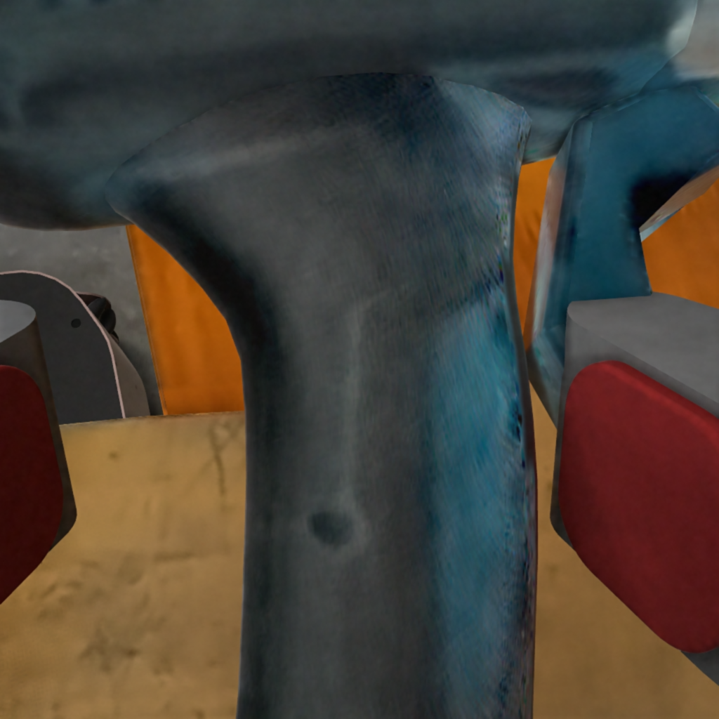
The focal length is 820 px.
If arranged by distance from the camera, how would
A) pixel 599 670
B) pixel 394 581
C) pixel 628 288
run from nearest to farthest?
pixel 394 581 < pixel 628 288 < pixel 599 670

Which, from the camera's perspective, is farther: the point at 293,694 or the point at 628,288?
the point at 628,288

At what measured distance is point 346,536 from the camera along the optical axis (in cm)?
9.7

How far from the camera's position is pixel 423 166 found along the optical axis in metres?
0.110

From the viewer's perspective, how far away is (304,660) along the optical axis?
0.096 metres

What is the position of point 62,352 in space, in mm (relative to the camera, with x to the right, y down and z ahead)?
(-364, -9, 1003)

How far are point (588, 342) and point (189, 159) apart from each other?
0.059 m

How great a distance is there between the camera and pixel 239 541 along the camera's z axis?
0.216m

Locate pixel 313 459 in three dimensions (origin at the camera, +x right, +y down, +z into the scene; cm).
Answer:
(-0.6, 1.2, 10.0)

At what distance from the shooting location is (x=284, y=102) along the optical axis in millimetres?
108

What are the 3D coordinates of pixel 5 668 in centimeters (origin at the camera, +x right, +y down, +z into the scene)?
(-8.9, 7.8, 20.5)

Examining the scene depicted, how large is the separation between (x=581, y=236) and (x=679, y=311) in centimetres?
1.8

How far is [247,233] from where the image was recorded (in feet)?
0.360

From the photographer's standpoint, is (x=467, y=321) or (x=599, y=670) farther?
(x=599, y=670)

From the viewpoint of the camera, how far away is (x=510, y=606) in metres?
0.100

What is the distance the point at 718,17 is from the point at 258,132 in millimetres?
70

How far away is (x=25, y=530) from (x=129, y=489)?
109 millimetres

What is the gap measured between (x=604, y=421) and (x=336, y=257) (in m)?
0.040

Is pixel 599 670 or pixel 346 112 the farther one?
pixel 599 670

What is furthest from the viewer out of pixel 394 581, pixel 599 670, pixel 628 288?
pixel 599 670

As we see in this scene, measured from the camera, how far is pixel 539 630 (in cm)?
21.3

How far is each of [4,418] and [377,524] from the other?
5.0 centimetres

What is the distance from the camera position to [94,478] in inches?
8.64
